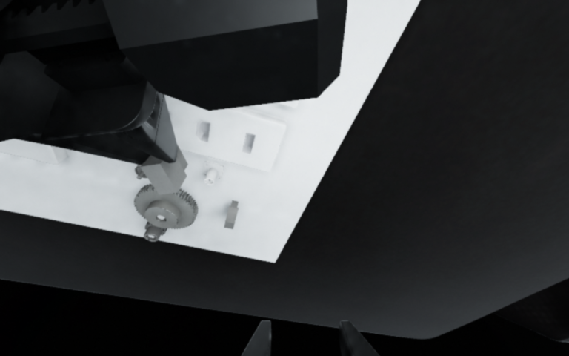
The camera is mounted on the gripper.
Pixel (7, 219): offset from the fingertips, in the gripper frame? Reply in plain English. Move the gripper 358 mm left, 67 mm down and 187 mm forward.
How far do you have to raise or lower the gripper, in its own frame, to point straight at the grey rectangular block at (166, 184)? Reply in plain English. It's 41 mm up in the gripper's frame.
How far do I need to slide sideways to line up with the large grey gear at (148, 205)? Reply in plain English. 150 mm left, more or less.
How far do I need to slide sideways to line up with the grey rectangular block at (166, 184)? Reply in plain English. 77 mm left, more or less.
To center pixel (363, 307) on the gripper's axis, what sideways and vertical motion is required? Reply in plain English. Go 135 mm right and 289 mm down.
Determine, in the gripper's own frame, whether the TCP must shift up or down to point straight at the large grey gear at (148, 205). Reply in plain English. Shift down.
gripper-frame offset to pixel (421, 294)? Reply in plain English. The TCP reaches pixel (421, 294) after a tool-frame translation of 217 mm right, 232 mm down and 221 mm forward.
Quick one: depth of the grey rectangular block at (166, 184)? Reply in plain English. 139 mm.
